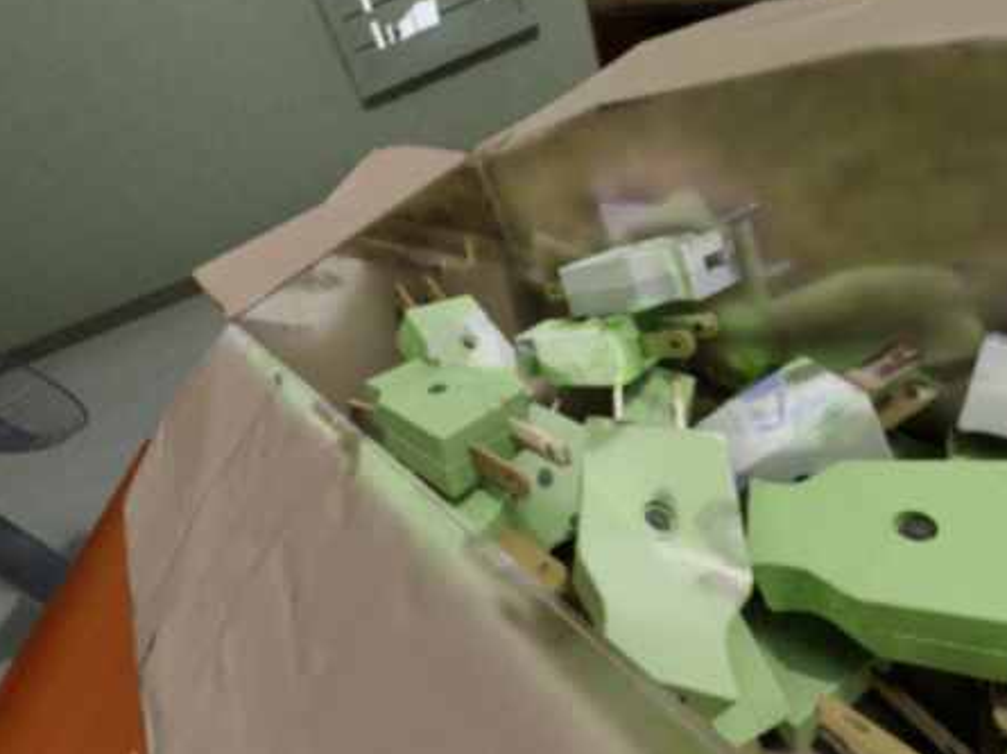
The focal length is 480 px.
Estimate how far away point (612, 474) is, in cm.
9.0
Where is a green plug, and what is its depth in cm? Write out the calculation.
Position in the image: (888, 526)
Edges: (947, 669), (990, 460)
Apparent size = √((990 - 947)² + (669 - 460)²) = 213 px
Physical size ≈ 3.3 cm
Depth = focal length × physical size / apparent size = 480 × 3.3 / 213 = 7.4 cm
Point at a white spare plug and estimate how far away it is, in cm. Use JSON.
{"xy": [734, 420], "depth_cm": 10.6}
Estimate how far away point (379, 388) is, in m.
0.134
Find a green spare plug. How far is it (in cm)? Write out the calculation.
Position in the image: (634, 524)
Edges: (577, 541), (748, 552)
Apparent size = √((748 - 577)² + (552 - 541)²) = 171 px
Physical size ≈ 2.7 cm
Depth = focal length × physical size / apparent size = 480 × 2.7 / 171 = 7.6 cm
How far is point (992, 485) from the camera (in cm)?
7.5
